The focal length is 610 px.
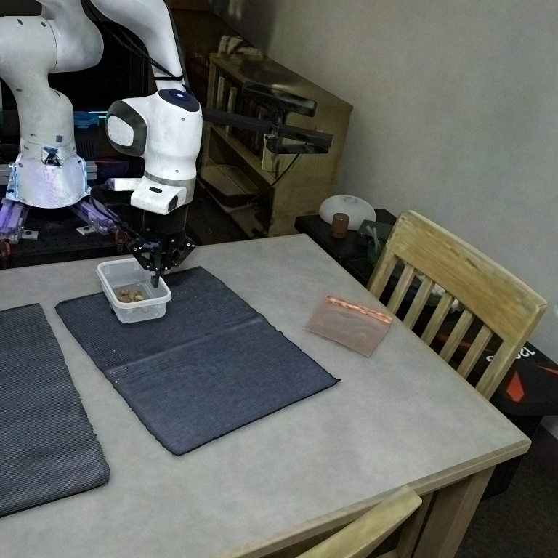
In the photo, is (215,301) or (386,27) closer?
(215,301)

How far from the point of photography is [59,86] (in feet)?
5.630

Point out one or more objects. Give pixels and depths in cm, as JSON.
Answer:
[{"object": "chair", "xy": [421, 235], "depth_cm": 136.2}, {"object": "dark blue cloth", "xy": [198, 402], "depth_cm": 97.1}]

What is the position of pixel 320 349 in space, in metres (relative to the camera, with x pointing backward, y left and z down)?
(-1.141, -0.078, 0.131)

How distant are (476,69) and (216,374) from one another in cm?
155.6

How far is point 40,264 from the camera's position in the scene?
1.292 m

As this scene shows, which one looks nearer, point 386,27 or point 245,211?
point 386,27

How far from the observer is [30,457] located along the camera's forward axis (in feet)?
2.735

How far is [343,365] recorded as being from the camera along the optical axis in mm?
1108

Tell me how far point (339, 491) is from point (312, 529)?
75mm

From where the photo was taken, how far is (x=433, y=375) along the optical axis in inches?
44.06

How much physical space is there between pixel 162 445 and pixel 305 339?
0.374 meters

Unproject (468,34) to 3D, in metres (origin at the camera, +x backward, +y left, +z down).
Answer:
(-2.080, -0.645, -0.833)

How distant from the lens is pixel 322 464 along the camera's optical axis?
35.41 inches

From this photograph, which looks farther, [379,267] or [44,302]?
[379,267]

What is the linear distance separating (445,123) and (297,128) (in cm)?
90.2

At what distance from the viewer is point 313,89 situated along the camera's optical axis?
283.4cm

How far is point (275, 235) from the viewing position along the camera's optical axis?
287.2 centimetres
